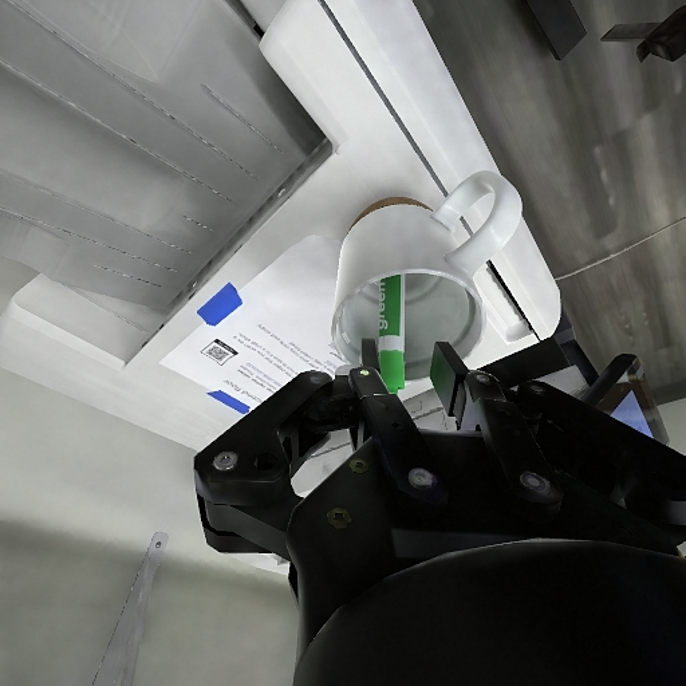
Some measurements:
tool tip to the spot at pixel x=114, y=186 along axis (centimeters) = 18.4
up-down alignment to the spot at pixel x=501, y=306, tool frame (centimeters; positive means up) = -1.9
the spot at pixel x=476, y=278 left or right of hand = right
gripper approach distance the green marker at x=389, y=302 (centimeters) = 4.8
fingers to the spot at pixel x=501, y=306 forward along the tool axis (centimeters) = 16.7
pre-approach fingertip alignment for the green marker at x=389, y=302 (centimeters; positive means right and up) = (-0.3, 1.7)
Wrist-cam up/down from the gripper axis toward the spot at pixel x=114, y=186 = up
